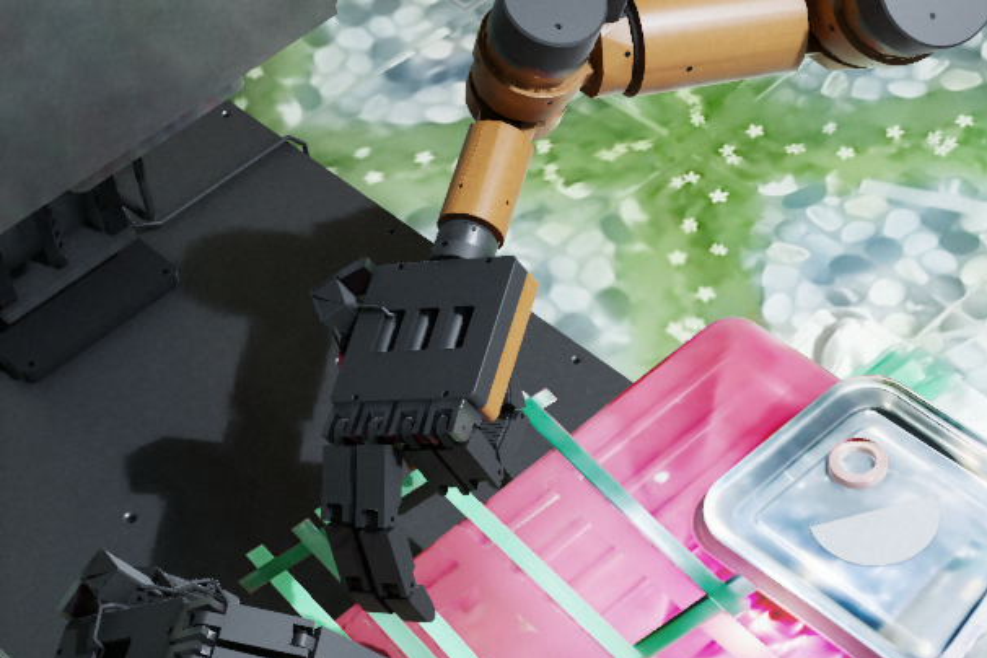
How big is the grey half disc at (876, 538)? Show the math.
True size ≈ 8.8 cm
Opposite edges: (827, 551), (939, 522)
Apparent size = √((939 - 827)² + (551 - 522)²) = 116 px
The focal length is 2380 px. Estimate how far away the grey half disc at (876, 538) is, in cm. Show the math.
Depth = focal length × true size / apparent size = 2380 × 8.8 / 116 = 180.6 cm
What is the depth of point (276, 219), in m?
2.177
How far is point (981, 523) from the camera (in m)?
1.793
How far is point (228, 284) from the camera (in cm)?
212.7
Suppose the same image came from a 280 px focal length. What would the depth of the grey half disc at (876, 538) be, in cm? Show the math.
Depth = focal length × true size / apparent size = 280 × 8.8 / 116 = 21.2 cm
